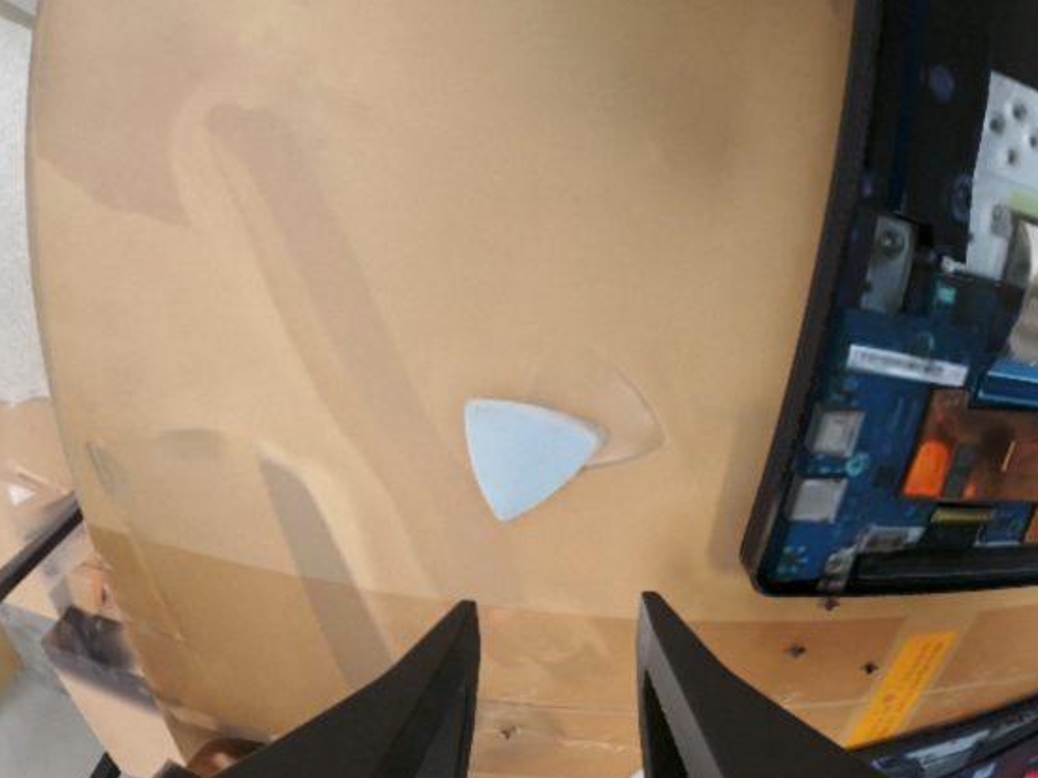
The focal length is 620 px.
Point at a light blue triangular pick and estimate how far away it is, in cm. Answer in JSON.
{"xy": [505, 439], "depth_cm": 16.0}
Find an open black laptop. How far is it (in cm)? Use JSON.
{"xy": [1023, 304], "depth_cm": 13.0}
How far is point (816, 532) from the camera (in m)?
0.158
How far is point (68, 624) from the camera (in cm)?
66.7
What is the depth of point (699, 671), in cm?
7.2
